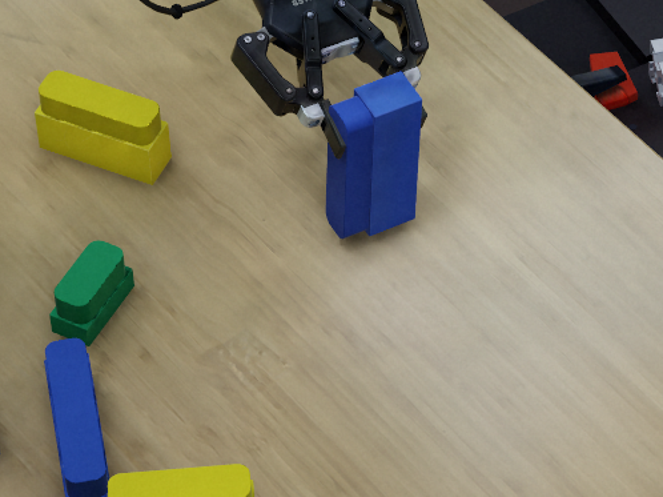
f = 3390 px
What's the grasp width for the large blue block seen at (377, 120)? Answer in feet.
=> 0.2 feet.
What's the z-distance of the yellow block seen at (132, 143) from the camera? Answer in feet.
=> 8.1 feet.
Looking at this photo, what's the depth of the long blue block seen at (92, 463)? Answer in feet.
=> 7.4 feet.
